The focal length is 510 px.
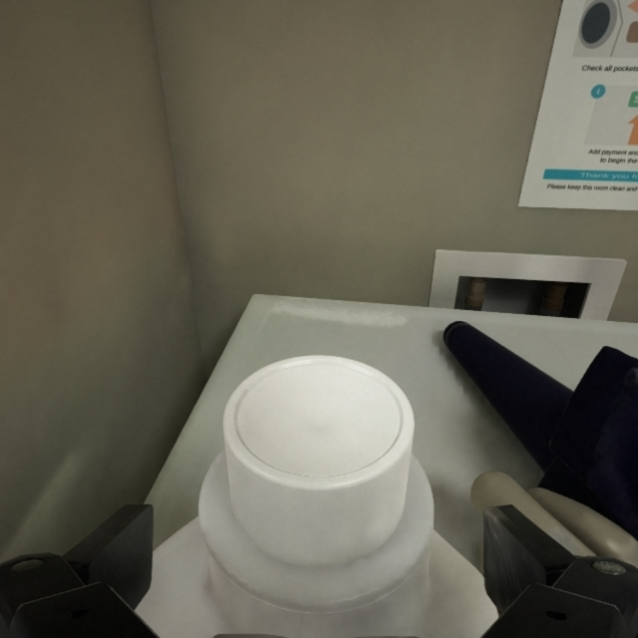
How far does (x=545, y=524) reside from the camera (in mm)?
314

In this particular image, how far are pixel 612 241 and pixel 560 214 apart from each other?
92 mm

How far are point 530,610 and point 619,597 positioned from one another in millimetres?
22

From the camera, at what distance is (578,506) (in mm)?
336

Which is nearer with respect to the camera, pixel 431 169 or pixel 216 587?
pixel 216 587

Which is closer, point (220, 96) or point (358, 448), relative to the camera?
point (358, 448)

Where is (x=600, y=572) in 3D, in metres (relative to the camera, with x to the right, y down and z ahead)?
(0.047, 0.043, 0.086)

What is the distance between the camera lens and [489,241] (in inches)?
30.52

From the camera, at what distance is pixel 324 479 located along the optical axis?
0.345ft

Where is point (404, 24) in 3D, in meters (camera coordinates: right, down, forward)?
(0.105, -0.364, 0.634)

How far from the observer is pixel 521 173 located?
0.717 m

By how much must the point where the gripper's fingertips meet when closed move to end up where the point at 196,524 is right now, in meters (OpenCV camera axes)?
(-0.038, 0.006, 0.018)

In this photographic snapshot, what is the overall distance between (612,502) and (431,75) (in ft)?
1.797

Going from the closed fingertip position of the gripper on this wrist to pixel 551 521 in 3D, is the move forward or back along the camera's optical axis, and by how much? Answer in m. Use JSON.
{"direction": "forward", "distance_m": 0.173}

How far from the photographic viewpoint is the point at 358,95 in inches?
26.87

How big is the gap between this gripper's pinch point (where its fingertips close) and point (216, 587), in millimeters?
31

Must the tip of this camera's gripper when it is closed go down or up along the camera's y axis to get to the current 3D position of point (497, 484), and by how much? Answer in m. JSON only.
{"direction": "down", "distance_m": 0.058}

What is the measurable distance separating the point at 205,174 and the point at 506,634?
76.8 cm

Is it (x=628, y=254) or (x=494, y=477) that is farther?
(x=628, y=254)

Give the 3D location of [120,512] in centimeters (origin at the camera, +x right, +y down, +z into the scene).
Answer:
(-4.7, 4.6, 12.2)

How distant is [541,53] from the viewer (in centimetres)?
63.6

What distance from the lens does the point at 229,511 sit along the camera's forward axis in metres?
0.131

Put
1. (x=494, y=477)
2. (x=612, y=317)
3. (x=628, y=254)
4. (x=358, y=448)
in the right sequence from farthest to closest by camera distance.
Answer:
(x=612, y=317), (x=628, y=254), (x=494, y=477), (x=358, y=448)

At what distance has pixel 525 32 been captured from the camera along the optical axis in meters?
0.626

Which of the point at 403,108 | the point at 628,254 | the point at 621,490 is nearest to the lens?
the point at 621,490

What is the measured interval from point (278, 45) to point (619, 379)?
566mm

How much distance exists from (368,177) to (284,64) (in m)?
0.187
